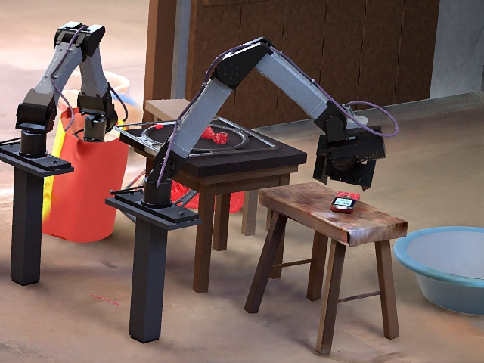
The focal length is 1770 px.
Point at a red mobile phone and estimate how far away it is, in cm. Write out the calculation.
Position in the image: (345, 205)
Edges: (332, 200), (356, 204)
Size in the image = sqrt((356 - 332)^2 + (204 - 200)^2) = 24 px
Physical size ≈ 5.8 cm
Distance = focal length * physical size / size in the image = 1770 * 5.8 / 24 = 427.8 cm
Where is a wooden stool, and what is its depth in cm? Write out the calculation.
Position in the image: (347, 231)
Edges: (317, 352), (335, 212)
Size in the image = sqrt((335 - 317)^2 + (352 - 212)^2) = 141 px
Physical size ≈ 32.2 cm
Distance = focal length * physical size / size in the image = 1770 * 32.2 / 141 = 404.2 cm
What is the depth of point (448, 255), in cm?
460.1
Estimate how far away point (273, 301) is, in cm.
438.1
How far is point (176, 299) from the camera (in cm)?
435.7
